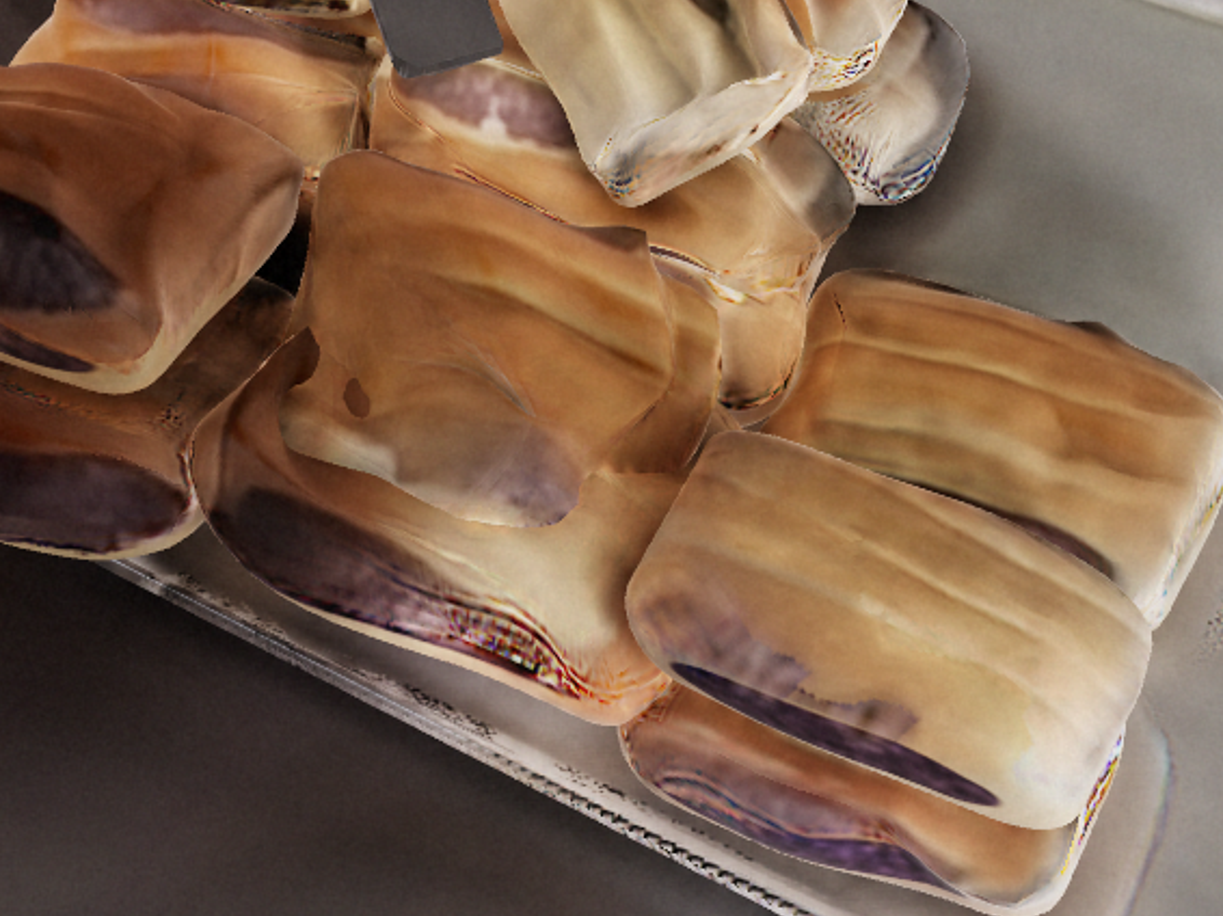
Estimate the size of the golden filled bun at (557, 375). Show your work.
True size ~ 10.5 cm
Opposite edges: (296, 298), (708, 420)
Apparent size = sqrt((708 - 296)**2 + (420 - 298)**2) = 430 px
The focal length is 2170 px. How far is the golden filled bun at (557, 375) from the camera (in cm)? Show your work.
Depth = focal length * true size / apparent size = 2170 * 10.5 / 430 = 53.0 cm
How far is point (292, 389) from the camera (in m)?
0.513
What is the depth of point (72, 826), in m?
0.500
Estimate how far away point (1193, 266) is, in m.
0.598
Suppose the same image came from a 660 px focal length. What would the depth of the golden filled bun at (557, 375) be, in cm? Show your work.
Depth = focal length * true size / apparent size = 660 * 10.5 / 430 = 16.1 cm
